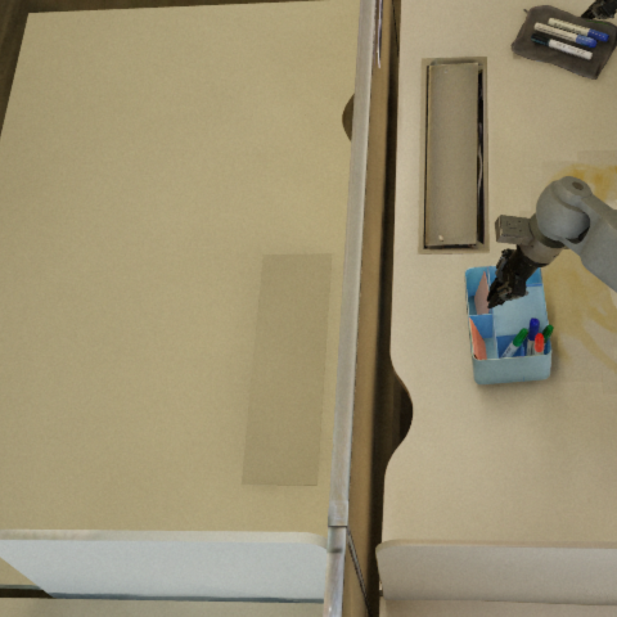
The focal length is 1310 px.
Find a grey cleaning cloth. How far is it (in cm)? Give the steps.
Pixel: (600, 54)
Opposite edges: (521, 25), (611, 54)
Span in the image = sqrt((611 - 521)^2 + (54 - 25)^2) = 95 px
Real span: about 20.7 cm
Distance = focal length * real span / span in the image = 1310 * 20.7 / 95 = 285.4 cm
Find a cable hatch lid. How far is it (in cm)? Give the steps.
Pixel: (458, 219)
Opposite edges: (426, 154), (476, 154)
Span in the image = 476 - 426 = 50 px
Real span: about 10.3 cm
Distance = focal length * real span / span in the image = 1310 * 10.3 / 50 = 269.9 cm
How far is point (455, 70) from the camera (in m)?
2.80
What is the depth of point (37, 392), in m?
2.54
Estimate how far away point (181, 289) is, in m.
2.62
